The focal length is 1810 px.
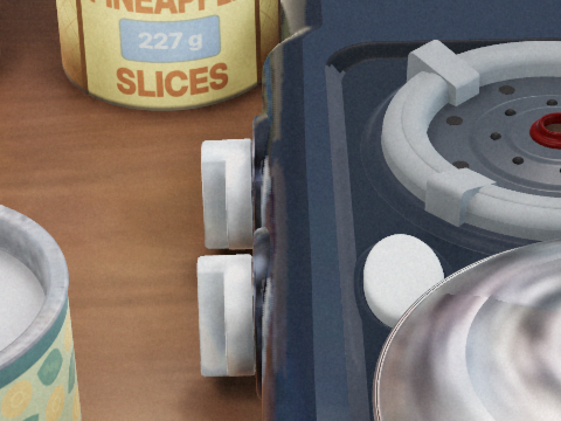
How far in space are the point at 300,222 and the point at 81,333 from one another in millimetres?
69

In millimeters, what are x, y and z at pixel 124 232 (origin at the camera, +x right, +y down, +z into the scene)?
(-40, 6, 462)

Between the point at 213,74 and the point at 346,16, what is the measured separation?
0.178 ft

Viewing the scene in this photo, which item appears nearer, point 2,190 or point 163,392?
point 163,392

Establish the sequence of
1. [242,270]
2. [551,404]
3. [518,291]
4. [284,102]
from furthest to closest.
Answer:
[284,102] → [242,270] → [518,291] → [551,404]

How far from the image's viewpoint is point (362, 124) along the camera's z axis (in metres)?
0.427

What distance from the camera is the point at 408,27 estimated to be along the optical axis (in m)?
0.461

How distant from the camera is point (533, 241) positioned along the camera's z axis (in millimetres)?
384

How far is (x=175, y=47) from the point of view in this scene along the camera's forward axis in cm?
49.7

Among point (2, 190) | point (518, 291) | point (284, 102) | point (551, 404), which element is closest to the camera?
point (551, 404)

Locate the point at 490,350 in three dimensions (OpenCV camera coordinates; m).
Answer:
(0.037, 0.025, 0.321)

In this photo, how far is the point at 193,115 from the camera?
0.507 m

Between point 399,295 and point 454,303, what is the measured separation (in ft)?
0.104

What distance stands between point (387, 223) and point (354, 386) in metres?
0.057

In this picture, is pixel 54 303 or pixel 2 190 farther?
pixel 2 190

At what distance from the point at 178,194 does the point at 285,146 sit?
0.064 m

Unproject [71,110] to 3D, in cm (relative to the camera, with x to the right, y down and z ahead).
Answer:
(-5.9, -2.8, 51.1)

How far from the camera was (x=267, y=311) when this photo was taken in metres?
0.377

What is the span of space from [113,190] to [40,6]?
10.7 centimetres

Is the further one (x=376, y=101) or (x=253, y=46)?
(x=253, y=46)

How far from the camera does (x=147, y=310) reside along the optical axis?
43.5cm

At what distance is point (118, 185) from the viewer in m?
0.479

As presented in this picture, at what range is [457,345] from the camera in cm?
32.4
